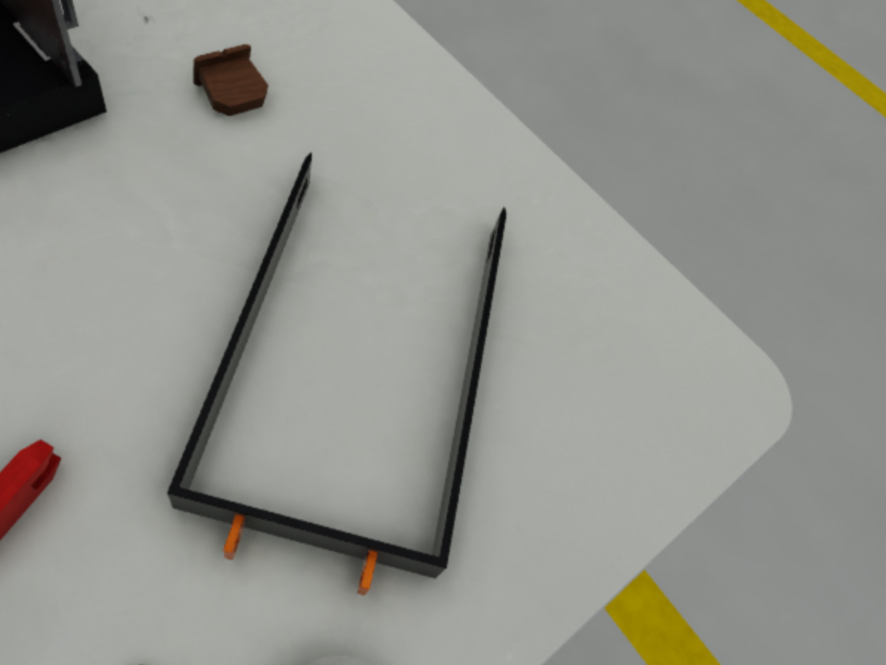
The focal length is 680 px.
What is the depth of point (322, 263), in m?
0.40
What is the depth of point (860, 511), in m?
1.14
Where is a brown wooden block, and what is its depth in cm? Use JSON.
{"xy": [230, 97], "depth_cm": 43.7}
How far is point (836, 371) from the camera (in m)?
1.28
